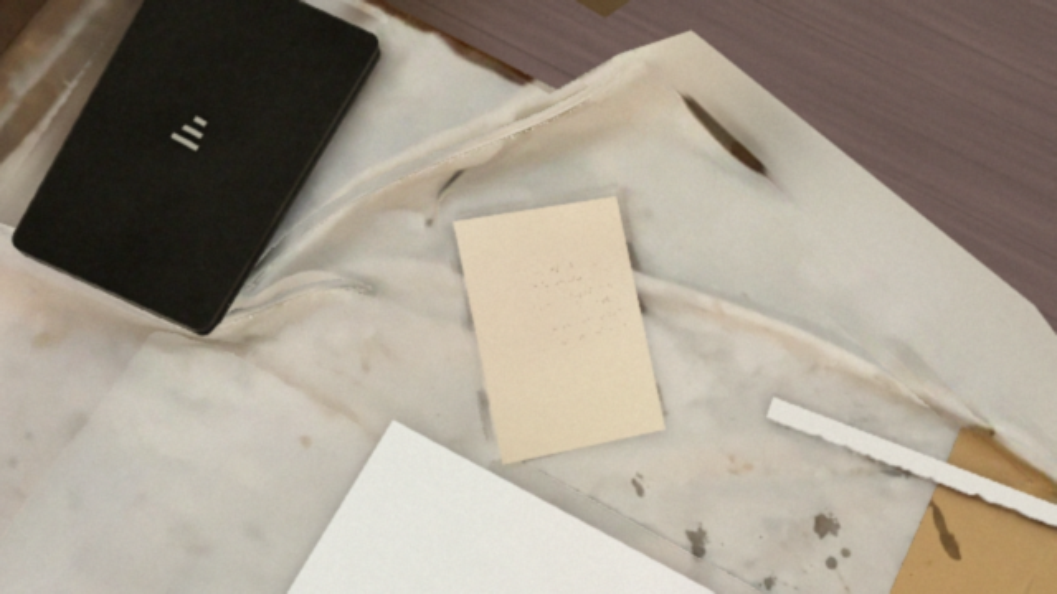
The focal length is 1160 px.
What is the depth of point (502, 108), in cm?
111.3
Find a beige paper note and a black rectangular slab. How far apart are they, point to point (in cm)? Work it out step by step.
Beige paper note: at (549, 312), depth ~ 103.7 cm
Black rectangular slab: at (154, 182), depth ~ 104.7 cm
Gap across the image ~ 37.4 cm
Depth gap = 104.7 - 103.7 = 1.0 cm
Straight-line distance = sqrt(gap across the image**2 + depth gap**2) = sqrt(37.4**2 + 1.0**2) = 37.4 cm
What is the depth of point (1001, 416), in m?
1.01
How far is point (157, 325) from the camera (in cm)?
102.3
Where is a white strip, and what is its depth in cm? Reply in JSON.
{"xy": [1028, 505], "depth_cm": 97.9}
